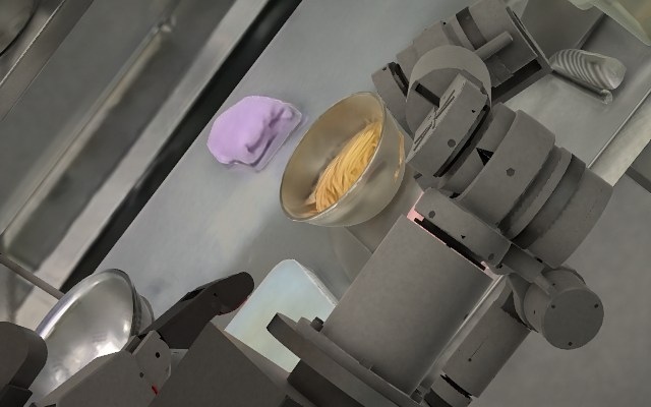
Determine whether pixel (254, 109) is positioned at a distance of less than 7 feet from the camera. (yes/no)
no
If I'm looking through this camera, how far away is the small bowl at (305, 160) in feet?
About 9.5 feet.
Can you tell if pixel (99, 350) is more than 21 feet away from the camera? (yes/no)
no
Depth-wise, pixel (579, 106) or the purple cloth at (254, 148): which comes first?
That would be pixel (579, 106).
Which is nearer to us in this shot, pixel (173, 365) or pixel (166, 387)?
Pixel (166, 387) is nearer the lens.
From where this photo was taken, how far away is pixel (284, 394) in feet?
Maybe 6.3 feet.
Let me know the depth of pixel (458, 385). (in feet)
8.1 feet or so.
How far are the small bowl at (305, 160) and the purple cloth at (254, 148) from each other in feet?
Just about 0.7 feet.
